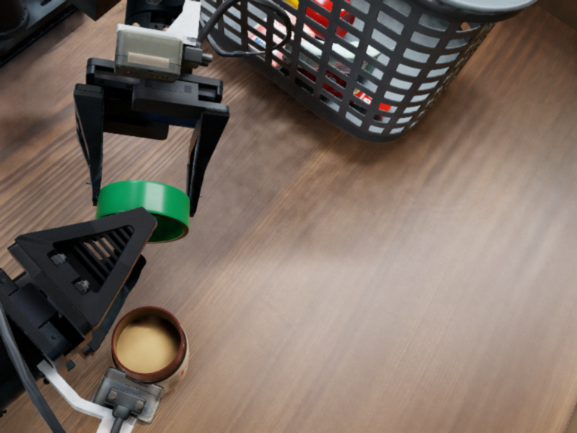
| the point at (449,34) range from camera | 50.5 cm |
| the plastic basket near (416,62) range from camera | 54.4 cm |
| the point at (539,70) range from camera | 82.0 cm |
